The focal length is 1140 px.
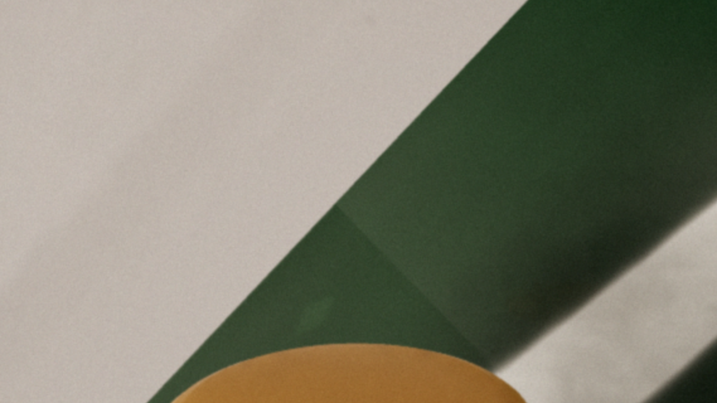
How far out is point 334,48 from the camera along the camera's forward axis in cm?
29.1

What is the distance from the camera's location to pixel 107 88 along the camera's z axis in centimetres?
30.9

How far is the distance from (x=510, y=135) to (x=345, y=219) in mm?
34

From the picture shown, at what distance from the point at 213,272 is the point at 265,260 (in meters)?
0.015

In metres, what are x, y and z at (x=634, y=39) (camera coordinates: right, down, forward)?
(0.048, -0.028, 0.201)

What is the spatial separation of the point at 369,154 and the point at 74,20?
0.093 meters

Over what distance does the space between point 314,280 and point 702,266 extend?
70 mm

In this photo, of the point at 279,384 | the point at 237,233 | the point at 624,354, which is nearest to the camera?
the point at 279,384

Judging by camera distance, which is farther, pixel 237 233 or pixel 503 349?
pixel 237 233

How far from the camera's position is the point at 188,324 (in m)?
0.299

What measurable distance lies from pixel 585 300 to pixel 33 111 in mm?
178

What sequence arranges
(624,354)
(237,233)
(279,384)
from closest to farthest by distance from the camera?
1. (279,384)
2. (624,354)
3. (237,233)

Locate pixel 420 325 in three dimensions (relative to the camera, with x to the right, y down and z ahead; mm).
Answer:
(11, 23, 210)

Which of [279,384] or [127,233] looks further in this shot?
[127,233]

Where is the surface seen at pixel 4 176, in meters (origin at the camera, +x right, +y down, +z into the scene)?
(-0.099, -0.007, 0.318)

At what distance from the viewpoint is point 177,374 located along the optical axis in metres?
0.222

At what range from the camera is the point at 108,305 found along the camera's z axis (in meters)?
0.306

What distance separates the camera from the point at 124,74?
1.010 feet

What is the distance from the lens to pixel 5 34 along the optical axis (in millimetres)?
319

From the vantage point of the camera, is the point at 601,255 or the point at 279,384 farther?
the point at 601,255

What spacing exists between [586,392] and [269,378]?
0.338ft

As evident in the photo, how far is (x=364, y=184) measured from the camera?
0.699 feet

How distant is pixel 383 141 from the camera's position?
28.6 cm
